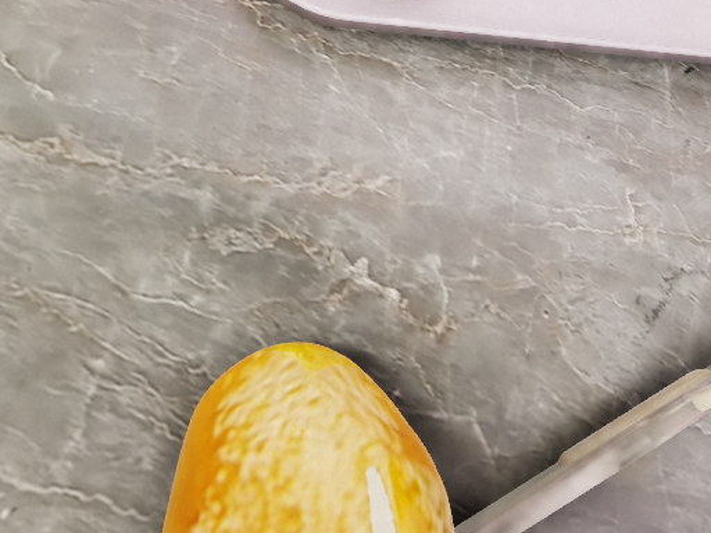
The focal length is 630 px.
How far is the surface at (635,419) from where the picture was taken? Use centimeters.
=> Close to 19 centimeters.
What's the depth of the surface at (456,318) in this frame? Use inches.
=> 8 inches from the camera.
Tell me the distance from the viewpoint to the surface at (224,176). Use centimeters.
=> I'd estimate 20 centimeters.
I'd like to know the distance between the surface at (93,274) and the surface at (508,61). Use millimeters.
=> approx 173 millimeters
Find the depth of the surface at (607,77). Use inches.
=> I'd say 10 inches.
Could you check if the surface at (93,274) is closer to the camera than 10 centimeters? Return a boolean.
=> False
